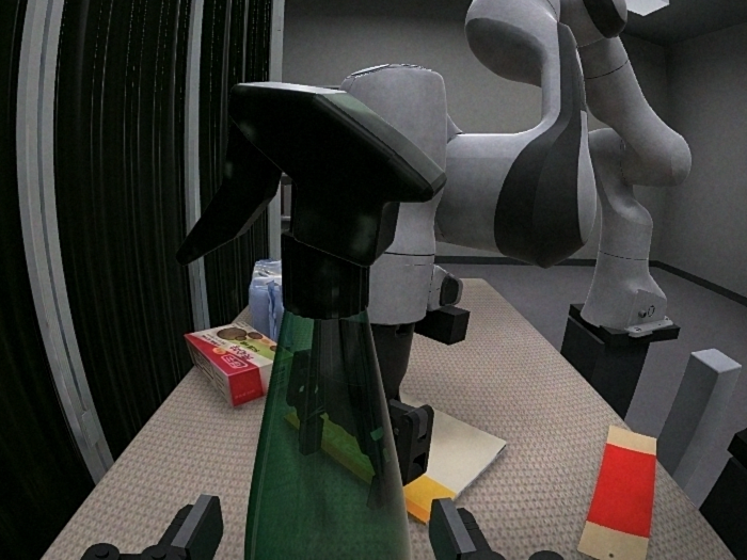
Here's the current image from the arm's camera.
Q1. Is the tool tip closer to the point at (553, 58) or the red strip near (620, 539)? Tell me briefly.
A1. the red strip near (620, 539)

Q2. fingertips to the point at (620, 550), full move in tool frame pls
Report lengths in millimetres. Tell me briefly.
A2. 245mm right, 145mm down and 62mm forward to reach the point at (620, 550).

Q3. Sideways move to line up with the point at (528, 510), please. Report lengths in millimetres. Tell me briefly.
A3. 181mm right.

Q4. How far must I push the gripper forward so the fingertips line up with the point at (528, 510) (millimetres)? Answer in a sentence.
A4. It's 139mm.

